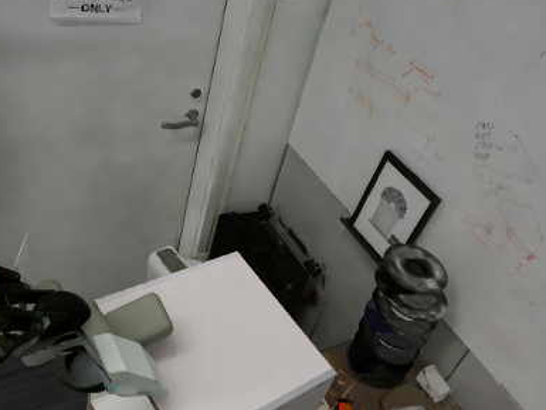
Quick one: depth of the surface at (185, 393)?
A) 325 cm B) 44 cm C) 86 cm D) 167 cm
C
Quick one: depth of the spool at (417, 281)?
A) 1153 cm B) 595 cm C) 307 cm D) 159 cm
D
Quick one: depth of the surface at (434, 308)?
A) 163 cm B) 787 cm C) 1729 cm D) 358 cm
A
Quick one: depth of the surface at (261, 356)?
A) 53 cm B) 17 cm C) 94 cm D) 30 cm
C
